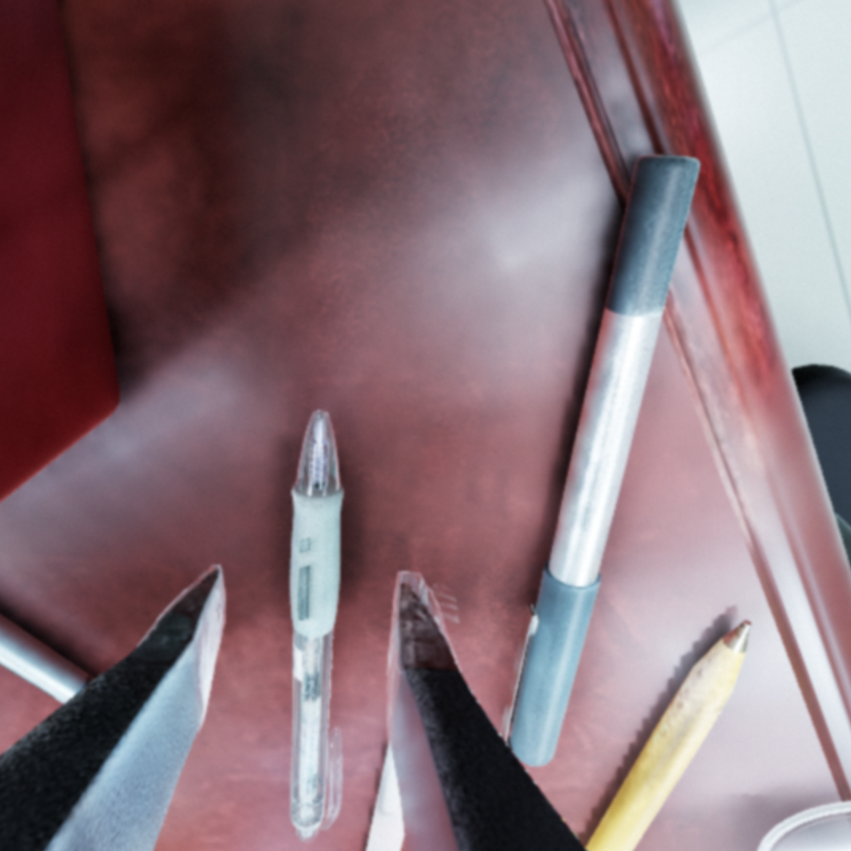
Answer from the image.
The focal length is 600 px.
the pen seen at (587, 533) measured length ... 3.1 in
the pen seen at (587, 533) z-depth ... 4.6 in
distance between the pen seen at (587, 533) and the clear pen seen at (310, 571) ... 2.3 in
